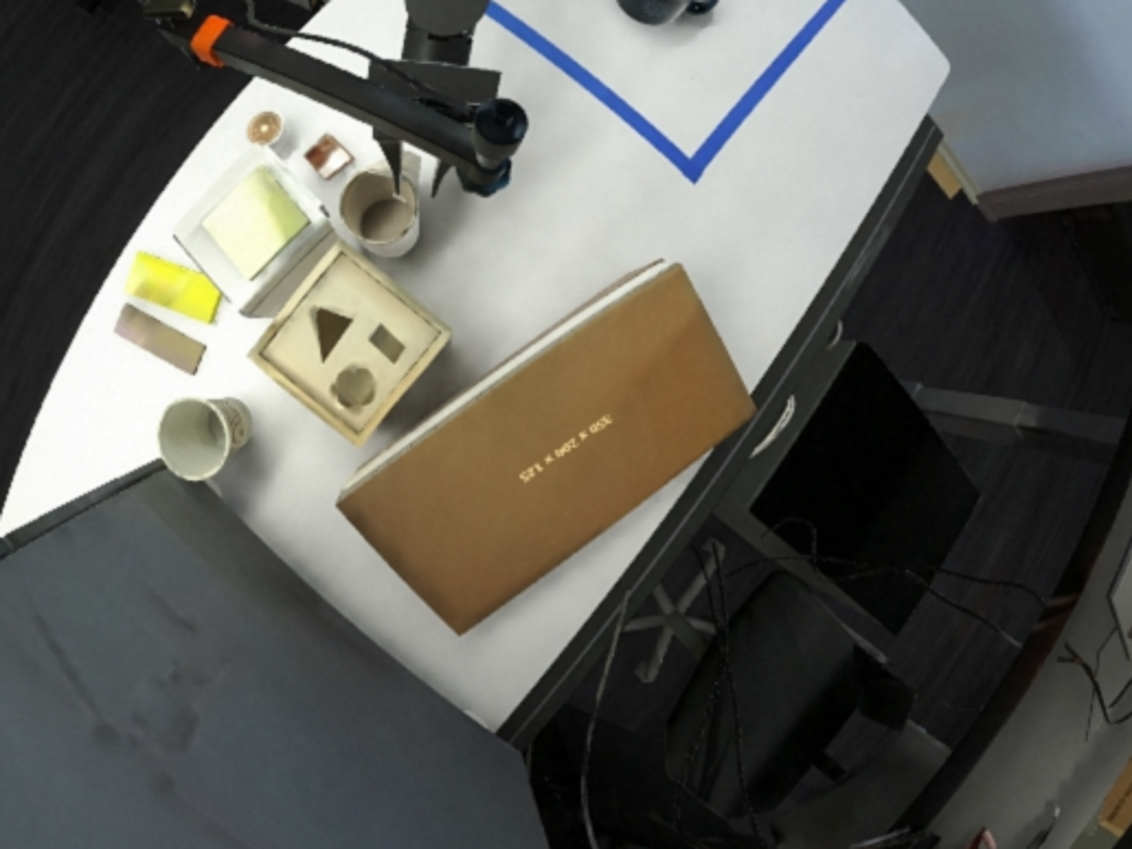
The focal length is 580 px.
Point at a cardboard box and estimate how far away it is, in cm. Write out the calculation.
Pixel: (617, 358)
Edges: (389, 565), (714, 329)
Size in pixels = √((714 − 389)² + (565 − 329)²) = 402 px
True size ≈ 39.9 cm
Depth = focal length × true size / size in pixels = 580 × 39.9 / 402 = 57.6 cm
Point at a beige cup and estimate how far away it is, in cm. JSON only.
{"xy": [367, 196], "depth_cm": 57.2}
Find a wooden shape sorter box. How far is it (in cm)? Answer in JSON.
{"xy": [385, 409], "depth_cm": 51.2}
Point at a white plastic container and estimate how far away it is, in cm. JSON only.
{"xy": [281, 273], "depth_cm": 48.8}
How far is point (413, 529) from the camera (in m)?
0.53
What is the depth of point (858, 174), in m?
0.76
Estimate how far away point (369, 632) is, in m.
0.68
